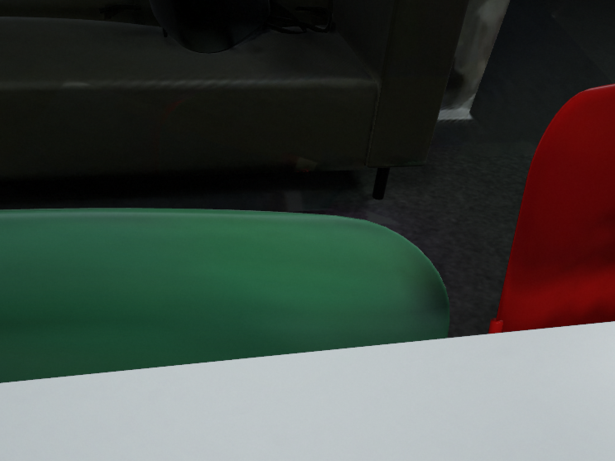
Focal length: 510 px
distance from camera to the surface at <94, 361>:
257 mm
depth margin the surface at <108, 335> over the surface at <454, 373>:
45 mm
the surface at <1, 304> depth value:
235 mm
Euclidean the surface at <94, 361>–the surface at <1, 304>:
52 mm
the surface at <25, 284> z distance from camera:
232 mm
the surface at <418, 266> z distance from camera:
229 mm
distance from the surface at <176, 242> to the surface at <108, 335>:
66 mm
